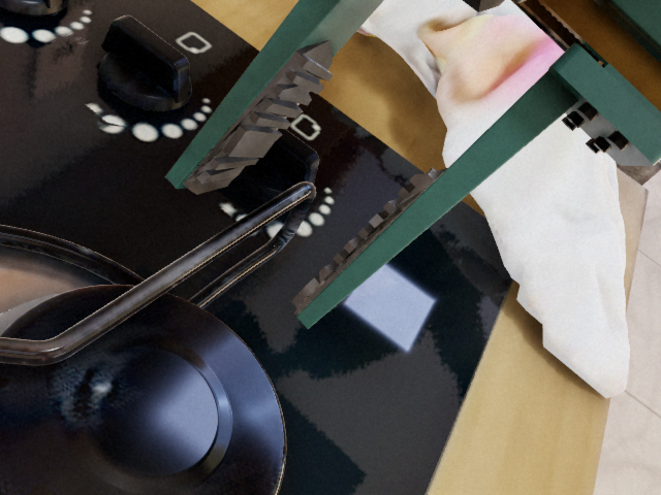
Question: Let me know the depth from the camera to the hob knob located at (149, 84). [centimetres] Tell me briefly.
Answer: Approximately 22.7 cm.

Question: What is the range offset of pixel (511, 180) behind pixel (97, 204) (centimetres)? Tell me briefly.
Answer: 6.6 cm farther.

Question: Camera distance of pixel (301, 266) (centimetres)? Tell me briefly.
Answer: It's 21.7 cm away.

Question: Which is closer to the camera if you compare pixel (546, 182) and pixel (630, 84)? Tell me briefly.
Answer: Pixel (630, 84), I think.

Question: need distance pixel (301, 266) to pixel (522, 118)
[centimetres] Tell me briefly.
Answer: That's roughly 10.4 cm.

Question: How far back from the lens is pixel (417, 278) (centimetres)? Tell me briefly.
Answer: It's 23.8 cm away.

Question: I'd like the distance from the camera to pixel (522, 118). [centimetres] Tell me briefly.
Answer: The depth is 13.2 cm.

